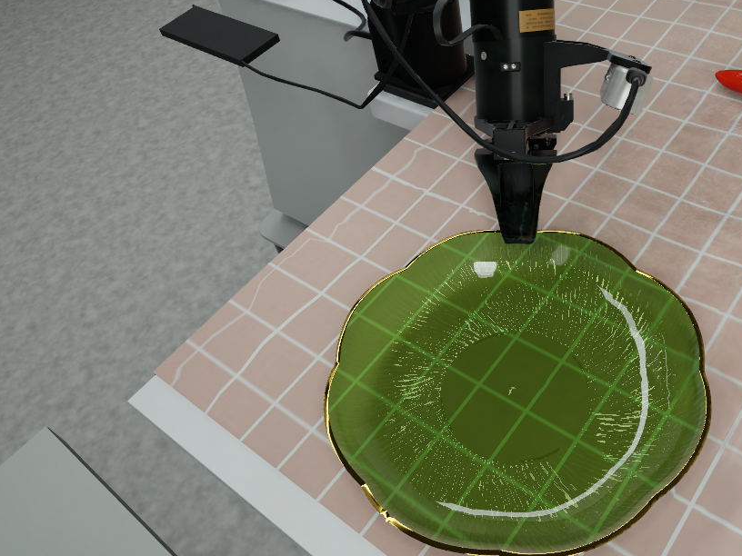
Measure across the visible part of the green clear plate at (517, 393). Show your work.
Physical size: about 24.9 cm
Edges: (324, 395), (711, 395)
Size in pixels = 711 - 324 = 387 px
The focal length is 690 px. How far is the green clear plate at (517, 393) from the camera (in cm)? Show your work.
Depth = focal length * physical size / size in pixels = 690 * 24.9 / 387 = 44.4 cm
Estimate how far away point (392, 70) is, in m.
0.683
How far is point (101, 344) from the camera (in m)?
1.572
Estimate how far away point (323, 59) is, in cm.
114.0
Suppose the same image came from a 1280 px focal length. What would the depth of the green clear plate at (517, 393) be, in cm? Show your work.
Depth = focal length * physical size / size in pixels = 1280 * 24.9 / 387 = 82.4 cm
